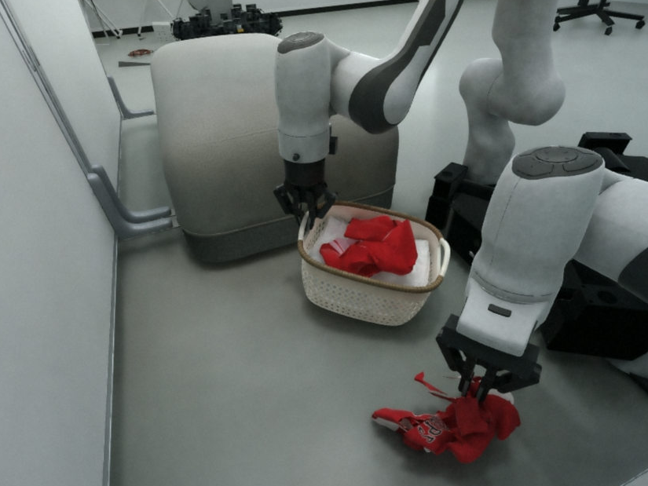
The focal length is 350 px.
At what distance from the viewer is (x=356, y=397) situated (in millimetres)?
622

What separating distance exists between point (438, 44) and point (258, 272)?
0.613 meters

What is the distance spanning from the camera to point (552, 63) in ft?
2.434

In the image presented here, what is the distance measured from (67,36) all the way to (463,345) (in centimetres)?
132.9

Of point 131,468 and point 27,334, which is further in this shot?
point 131,468

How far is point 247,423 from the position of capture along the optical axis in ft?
1.930

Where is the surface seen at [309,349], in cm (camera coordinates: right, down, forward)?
(-3.2, 22.2, 70.2)

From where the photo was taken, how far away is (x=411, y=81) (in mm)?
520

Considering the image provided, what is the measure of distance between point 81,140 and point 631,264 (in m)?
1.064

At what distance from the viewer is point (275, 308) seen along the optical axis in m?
0.789

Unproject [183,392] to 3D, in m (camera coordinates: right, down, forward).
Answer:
(-0.269, 0.286, 0.635)

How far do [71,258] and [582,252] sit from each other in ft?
2.408

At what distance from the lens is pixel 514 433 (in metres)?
0.572

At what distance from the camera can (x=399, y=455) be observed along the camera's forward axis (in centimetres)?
54.6

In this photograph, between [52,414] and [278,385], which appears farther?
[278,385]

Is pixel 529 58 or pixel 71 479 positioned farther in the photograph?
pixel 529 58

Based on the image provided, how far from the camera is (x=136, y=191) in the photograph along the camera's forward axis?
122.7 centimetres
